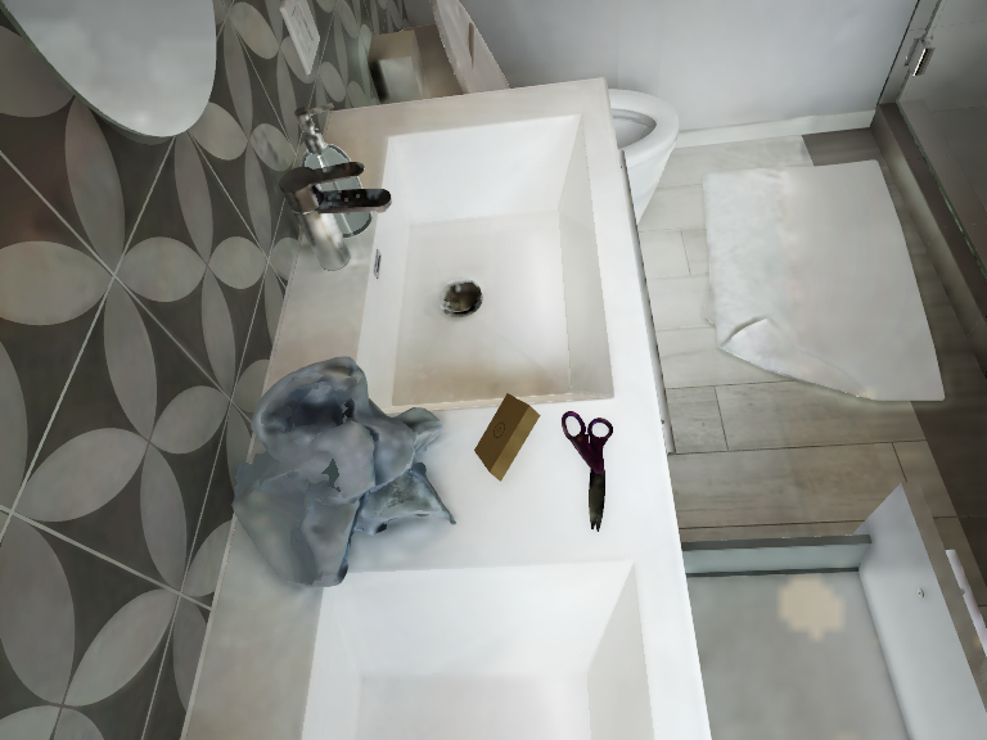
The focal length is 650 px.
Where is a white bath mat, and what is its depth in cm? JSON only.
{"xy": [793, 283], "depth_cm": 189.5}
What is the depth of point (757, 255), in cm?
197.2
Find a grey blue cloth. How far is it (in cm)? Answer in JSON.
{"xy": [291, 517], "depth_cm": 71.4}
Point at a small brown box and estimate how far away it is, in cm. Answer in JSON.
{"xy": [500, 447], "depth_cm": 70.2}
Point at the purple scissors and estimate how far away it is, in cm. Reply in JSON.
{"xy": [598, 502], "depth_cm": 68.3}
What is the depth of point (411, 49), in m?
1.45
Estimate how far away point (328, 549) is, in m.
0.66
